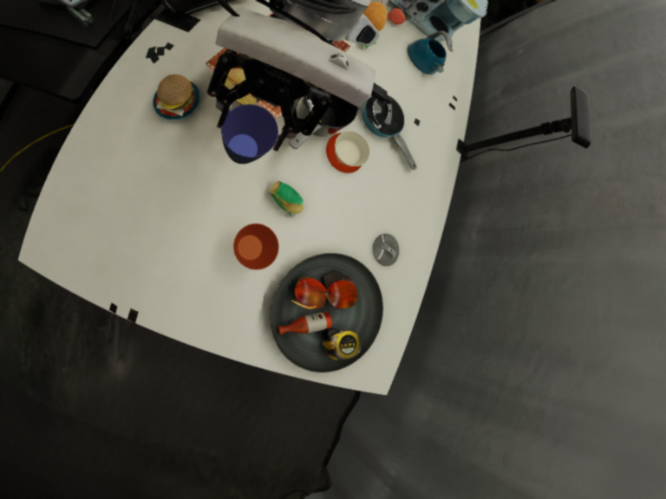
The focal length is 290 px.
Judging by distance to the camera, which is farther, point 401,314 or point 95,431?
point 95,431

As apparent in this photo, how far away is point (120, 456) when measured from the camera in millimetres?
958

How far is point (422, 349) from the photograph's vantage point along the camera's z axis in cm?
122.7

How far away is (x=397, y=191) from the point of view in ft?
2.291

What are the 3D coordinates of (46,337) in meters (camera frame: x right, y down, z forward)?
(-1.337, 0.411, 0.858)

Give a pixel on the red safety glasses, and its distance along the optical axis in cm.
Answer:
(340, 286), 60.0 cm

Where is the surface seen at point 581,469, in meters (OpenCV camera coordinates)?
(0.687, 0.611, 0.432)

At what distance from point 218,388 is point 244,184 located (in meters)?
1.094

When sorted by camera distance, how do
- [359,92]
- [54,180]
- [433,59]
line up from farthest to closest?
[433,59] > [54,180] > [359,92]

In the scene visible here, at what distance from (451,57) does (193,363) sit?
1.632 metres

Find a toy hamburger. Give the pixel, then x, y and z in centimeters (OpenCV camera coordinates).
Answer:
[168, 94], at (-29.7, -28.0, 42.2)

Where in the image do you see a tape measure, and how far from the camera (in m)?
[332,338], 0.570 m

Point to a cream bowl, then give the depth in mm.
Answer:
[354,145], 635 mm

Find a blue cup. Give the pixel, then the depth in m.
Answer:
[239, 139], 0.422 m

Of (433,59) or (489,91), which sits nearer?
(433,59)

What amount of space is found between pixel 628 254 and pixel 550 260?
28.9 centimetres

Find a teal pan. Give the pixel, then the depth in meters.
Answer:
(403, 147), 0.679 meters

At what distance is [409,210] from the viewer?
71.3 cm

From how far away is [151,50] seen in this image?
0.452 meters

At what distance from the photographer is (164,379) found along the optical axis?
110.7cm

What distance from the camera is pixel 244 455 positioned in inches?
48.77

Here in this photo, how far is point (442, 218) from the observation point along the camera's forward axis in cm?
76.1

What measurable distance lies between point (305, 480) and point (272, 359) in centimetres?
141.1
